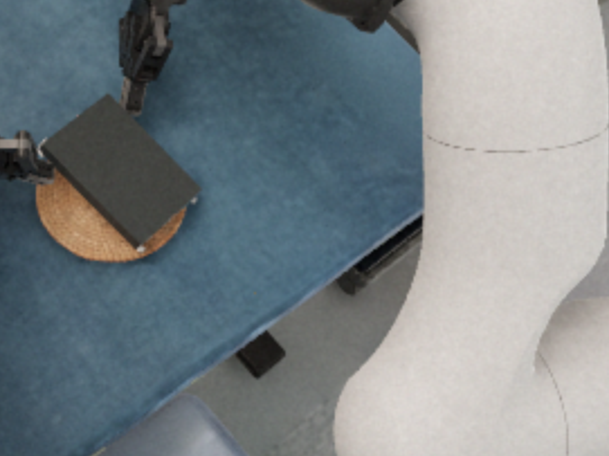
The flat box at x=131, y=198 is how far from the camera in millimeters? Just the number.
1061
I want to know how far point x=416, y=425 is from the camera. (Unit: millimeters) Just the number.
622
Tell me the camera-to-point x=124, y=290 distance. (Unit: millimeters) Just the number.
1055
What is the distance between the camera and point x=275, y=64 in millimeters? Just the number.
1232
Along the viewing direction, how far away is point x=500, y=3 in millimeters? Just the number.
558
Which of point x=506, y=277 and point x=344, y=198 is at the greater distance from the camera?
point x=344, y=198
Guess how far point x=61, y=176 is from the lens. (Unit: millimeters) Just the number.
1093
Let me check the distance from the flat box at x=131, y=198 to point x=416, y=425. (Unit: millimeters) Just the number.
524
